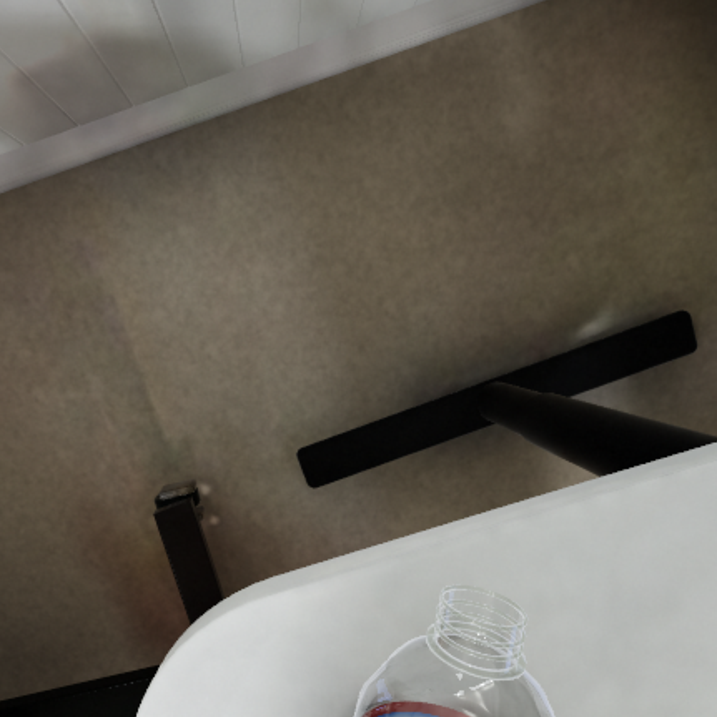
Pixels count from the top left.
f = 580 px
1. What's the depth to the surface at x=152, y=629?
92.3cm
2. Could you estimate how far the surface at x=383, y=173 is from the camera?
93.5cm
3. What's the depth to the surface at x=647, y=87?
98.1cm
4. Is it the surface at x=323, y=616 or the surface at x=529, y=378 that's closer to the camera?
the surface at x=323, y=616
